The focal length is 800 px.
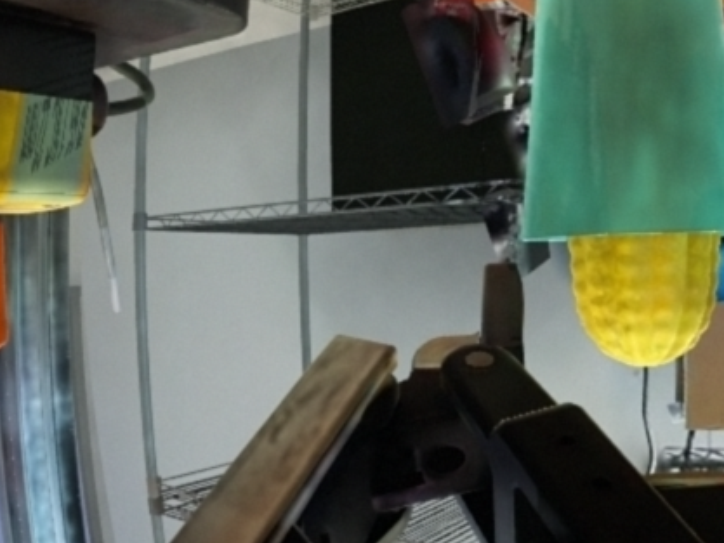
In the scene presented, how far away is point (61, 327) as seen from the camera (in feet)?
1.166

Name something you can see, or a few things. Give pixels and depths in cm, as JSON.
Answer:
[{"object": "teal cup", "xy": [632, 4], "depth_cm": 13.9}]

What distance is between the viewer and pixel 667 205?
0.135m

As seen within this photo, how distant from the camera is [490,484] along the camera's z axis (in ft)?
0.409

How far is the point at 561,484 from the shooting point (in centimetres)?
8.7

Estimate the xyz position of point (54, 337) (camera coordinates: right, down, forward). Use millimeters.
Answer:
(-142, 31, 352)

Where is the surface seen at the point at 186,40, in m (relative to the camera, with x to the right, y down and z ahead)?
(-0.061, -0.076, 0.261)

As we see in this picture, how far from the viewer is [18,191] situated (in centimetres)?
22.9

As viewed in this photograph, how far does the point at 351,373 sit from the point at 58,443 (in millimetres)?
281

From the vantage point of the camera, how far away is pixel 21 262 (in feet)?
1.102

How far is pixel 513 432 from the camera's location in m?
0.097

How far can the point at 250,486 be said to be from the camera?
0.093 metres
